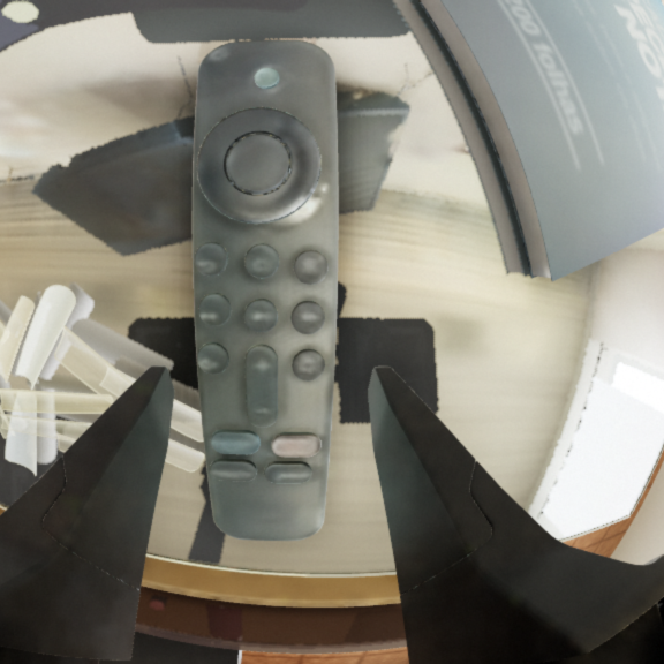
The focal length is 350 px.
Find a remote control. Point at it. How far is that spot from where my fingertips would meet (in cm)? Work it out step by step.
Where the fingertips would meet: at (269, 381), depth ≈ 8.7 cm
Remote control: at (256, 455), depth ≈ 9.0 cm
Forward = object depth − fingertip depth = 9.0 − 8.7 = 0.3 cm
Right of the fingertips ≈ -0.4 cm
Down from the fingertips ≈ 2.1 cm
Straight-line distance = √(forward² + right² + down²) = √(0.3² + (-0.4)² + 2.1²) = 2.2 cm
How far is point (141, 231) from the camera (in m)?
0.10
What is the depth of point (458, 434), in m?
0.11
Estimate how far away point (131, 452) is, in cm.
6.3
